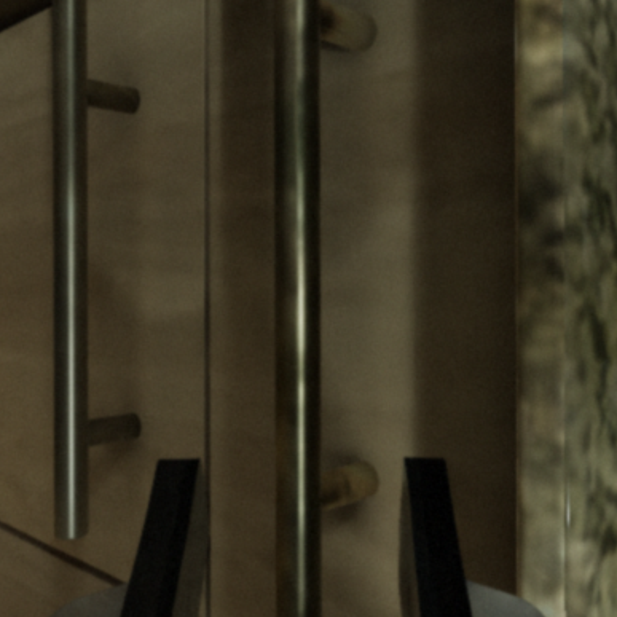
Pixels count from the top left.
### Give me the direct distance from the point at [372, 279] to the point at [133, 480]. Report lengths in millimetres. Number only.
146

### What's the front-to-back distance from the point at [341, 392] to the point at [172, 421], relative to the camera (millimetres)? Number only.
60

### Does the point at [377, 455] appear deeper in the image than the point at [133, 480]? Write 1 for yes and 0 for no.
0

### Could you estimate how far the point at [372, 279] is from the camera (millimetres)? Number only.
220

